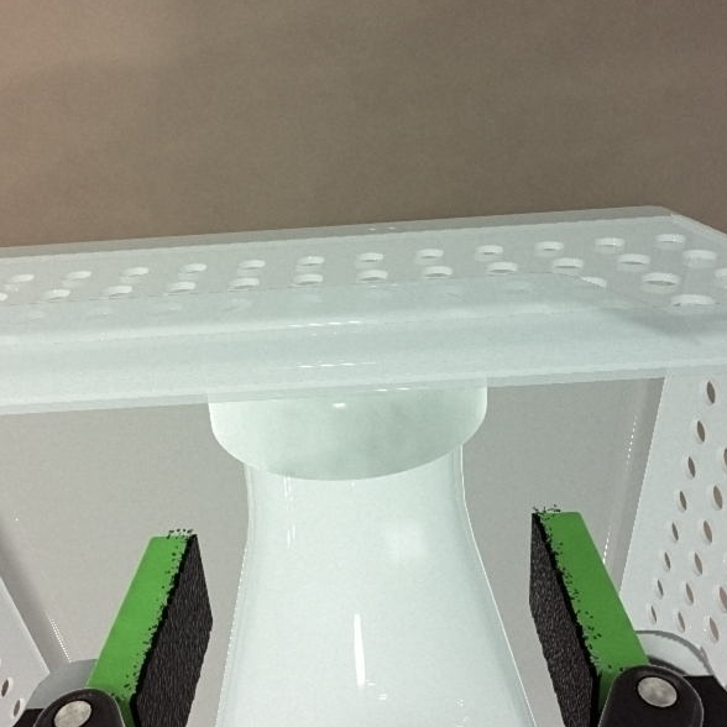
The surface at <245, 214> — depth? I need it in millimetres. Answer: 160mm.
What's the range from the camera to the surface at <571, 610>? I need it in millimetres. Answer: 118mm.
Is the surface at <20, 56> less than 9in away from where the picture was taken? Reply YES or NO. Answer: YES.
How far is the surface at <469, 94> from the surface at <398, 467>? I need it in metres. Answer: 0.076m.
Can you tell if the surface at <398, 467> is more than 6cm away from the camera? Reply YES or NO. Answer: YES.
